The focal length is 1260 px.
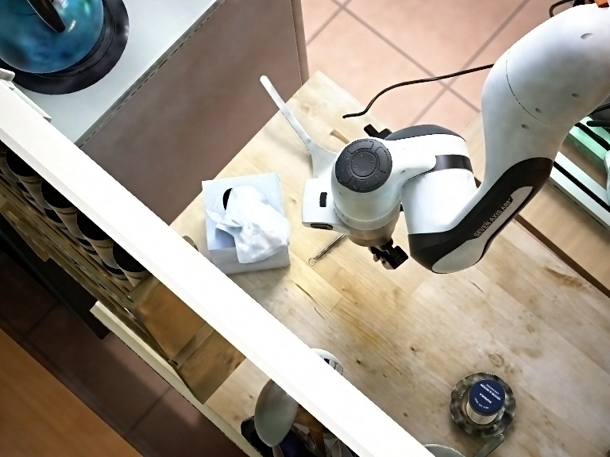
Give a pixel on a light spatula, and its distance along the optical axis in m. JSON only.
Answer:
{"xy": [325, 167], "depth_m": 1.991}

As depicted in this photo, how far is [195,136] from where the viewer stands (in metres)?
2.429

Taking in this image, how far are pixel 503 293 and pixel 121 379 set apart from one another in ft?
3.894

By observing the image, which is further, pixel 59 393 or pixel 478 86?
pixel 478 86

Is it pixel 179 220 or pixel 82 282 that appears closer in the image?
pixel 82 282

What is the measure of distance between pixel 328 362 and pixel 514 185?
39.1cm

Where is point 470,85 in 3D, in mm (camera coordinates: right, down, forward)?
(397, -344, 3010)

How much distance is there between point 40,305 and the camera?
113.98 inches

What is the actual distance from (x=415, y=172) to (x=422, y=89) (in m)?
1.509

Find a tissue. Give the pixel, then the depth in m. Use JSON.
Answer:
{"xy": [271, 226], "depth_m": 1.815}

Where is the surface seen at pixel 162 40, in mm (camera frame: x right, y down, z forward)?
(-236, -312, 2078)

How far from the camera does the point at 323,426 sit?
1.656 m

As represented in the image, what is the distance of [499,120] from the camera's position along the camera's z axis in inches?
53.89

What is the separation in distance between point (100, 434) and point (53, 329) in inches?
10.61

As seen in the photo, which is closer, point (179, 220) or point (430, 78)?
point (430, 78)

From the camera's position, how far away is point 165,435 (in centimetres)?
278.6

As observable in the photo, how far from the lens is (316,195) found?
1.664 m

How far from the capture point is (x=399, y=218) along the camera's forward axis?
1963 mm

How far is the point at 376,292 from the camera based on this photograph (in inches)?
75.91
